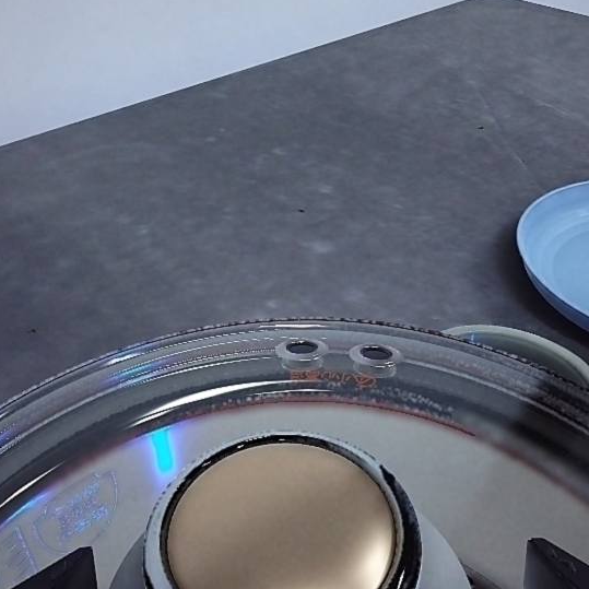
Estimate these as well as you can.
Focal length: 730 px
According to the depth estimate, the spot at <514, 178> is 61 centimeters from the camera.
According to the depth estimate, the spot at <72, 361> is 44 centimeters from the camera.
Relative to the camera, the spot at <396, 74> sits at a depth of 80 centimeters.
